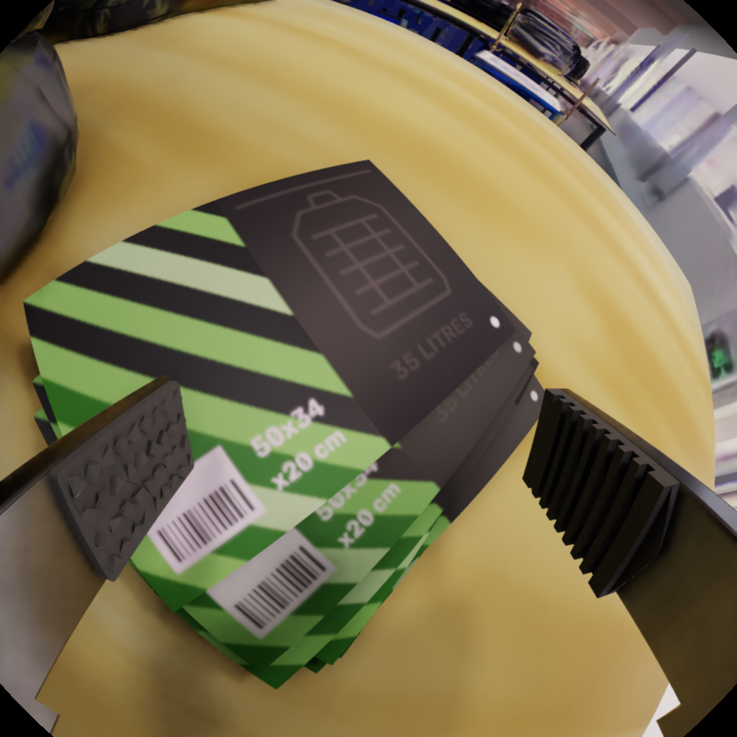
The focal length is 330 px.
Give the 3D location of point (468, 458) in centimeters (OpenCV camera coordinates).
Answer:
(4.4, 4.0, 14.0)

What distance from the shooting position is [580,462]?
2.01 inches

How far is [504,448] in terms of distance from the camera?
0.156 metres

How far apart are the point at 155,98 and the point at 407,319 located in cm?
28.6

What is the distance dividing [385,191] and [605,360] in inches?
9.12

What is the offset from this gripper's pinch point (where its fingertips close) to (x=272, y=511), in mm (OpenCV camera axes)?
(-31, 33, 31)

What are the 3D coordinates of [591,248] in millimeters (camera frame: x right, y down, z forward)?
(257, -138, 309)

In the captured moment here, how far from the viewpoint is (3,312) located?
3.84 inches

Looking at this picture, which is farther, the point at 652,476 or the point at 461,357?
the point at 461,357

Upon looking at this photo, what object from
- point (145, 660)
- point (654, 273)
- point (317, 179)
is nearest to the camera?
point (145, 660)

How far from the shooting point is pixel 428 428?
5.22 inches

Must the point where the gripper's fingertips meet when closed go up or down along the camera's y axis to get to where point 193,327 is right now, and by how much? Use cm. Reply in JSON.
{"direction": "up", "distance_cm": 2.9}

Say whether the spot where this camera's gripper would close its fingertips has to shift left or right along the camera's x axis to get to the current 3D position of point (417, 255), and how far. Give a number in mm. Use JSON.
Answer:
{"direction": "right", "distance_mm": 25}

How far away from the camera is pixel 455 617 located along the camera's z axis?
0.432 ft

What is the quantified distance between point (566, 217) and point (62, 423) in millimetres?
450

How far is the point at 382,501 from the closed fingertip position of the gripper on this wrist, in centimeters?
5.8

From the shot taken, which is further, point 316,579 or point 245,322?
point 245,322

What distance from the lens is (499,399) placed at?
152 mm

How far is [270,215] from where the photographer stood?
139mm

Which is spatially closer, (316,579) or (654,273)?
(316,579)

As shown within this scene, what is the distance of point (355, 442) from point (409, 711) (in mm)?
152

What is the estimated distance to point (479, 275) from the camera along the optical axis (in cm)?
21.2

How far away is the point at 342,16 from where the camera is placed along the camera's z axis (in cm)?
39.1

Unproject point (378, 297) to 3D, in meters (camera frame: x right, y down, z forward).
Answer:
(0.004, -0.031, 0.143)

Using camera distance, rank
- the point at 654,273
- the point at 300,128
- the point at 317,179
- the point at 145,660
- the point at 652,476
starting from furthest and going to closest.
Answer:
the point at 654,273, the point at 300,128, the point at 317,179, the point at 145,660, the point at 652,476

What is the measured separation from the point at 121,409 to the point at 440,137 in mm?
343

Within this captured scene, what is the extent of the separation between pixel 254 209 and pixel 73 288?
0.089 meters
